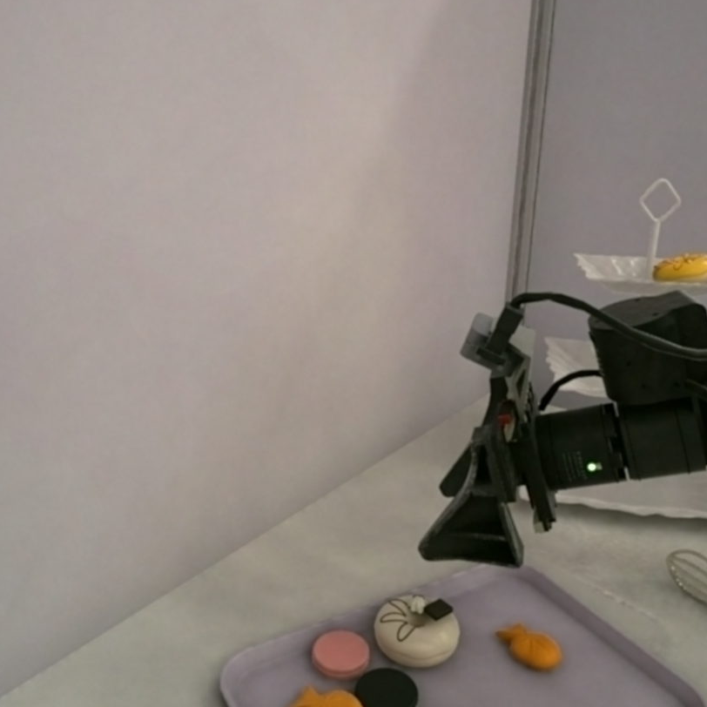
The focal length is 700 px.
the black cookie at <388, 703> depth value = 50.0 cm.
the small orange pastry at <543, 656> z-depth = 54.2 cm.
farther of the surface at <616, 434> and the surface at <265, 582> = The surface at <265, 582>.
the pink macaron at <338, 651> z-depth = 54.8 cm.
depth reading for the surface at <440, 466> = 88.3 cm.
